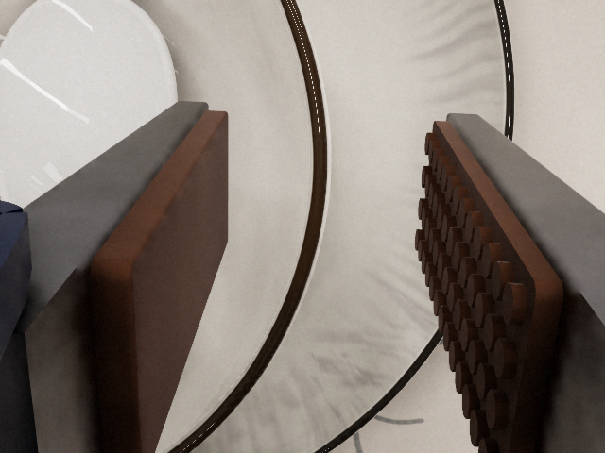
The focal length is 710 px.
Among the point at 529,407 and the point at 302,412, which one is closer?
the point at 529,407

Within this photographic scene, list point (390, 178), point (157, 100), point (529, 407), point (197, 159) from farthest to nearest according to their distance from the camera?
1. point (390, 178)
2. point (157, 100)
3. point (197, 159)
4. point (529, 407)

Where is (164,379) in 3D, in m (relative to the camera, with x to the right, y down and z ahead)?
(-0.013, 0.014, 0.065)

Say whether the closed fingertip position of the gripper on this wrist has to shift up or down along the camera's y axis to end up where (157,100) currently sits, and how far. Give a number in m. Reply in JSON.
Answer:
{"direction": "up", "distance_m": 0.019}

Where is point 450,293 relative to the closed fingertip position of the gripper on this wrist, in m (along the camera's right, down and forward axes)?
(0.013, 0.013, -0.026)

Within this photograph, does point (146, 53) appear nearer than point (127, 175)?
No

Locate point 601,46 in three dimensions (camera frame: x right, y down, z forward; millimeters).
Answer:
(70, -42, 167)

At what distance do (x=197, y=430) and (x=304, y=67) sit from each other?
55mm

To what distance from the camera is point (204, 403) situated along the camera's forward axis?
0.382 feet

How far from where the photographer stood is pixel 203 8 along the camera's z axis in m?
0.144

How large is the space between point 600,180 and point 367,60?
62mm

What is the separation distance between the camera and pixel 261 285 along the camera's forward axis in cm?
13.6

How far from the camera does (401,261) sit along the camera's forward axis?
0.158 m

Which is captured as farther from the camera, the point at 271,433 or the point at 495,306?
the point at 271,433

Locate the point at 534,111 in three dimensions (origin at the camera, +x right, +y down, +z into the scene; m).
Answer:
(0.055, -0.027, 0.170)

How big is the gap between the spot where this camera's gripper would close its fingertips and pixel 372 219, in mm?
64

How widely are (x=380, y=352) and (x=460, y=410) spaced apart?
3.8 centimetres

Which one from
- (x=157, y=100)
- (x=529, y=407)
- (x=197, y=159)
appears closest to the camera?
(x=529, y=407)

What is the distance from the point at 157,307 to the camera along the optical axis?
0.060 m

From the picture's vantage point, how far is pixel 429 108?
0.157 metres

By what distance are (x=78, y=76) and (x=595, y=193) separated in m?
0.121

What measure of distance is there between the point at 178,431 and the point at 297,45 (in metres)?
0.062

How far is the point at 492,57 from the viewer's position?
0.141 meters

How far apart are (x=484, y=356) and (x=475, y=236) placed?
11 mm

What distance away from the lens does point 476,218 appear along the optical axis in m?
0.067

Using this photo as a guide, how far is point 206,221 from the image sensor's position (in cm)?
8.5

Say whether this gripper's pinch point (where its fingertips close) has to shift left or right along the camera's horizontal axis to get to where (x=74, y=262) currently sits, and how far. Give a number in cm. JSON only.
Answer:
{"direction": "left", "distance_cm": 1.9}
